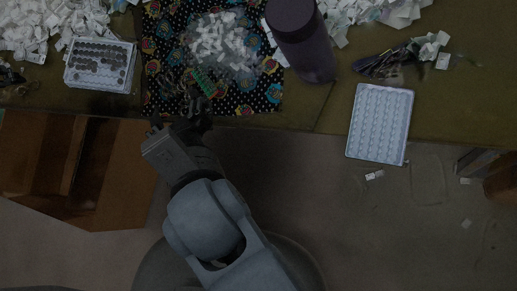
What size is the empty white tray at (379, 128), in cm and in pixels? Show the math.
Real size ≈ 12.9 cm
Opposite edges: (373, 162), (386, 86)
Size in pixels = √((386 - 373)² + (162 - 86)²) = 77 px
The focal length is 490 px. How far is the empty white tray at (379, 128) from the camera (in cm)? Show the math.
Distance from the camera = focal length · real size / size in pixels = 490 · 12.9 / 77 = 82.1 cm
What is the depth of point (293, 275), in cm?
55.6
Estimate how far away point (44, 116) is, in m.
1.619
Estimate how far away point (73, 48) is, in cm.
95.9
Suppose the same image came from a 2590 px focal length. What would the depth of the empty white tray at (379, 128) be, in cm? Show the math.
Distance from the camera = focal length · real size / size in pixels = 2590 · 12.9 / 77 = 433.9 cm
